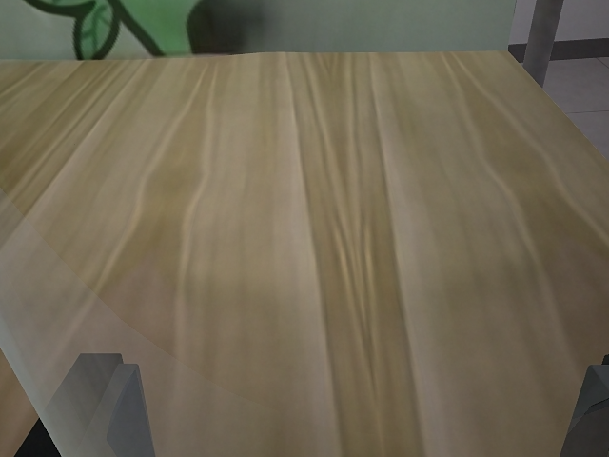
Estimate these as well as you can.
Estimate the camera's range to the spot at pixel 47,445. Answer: 66 mm
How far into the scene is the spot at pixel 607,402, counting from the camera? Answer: 77 mm
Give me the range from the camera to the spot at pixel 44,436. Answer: 68 mm
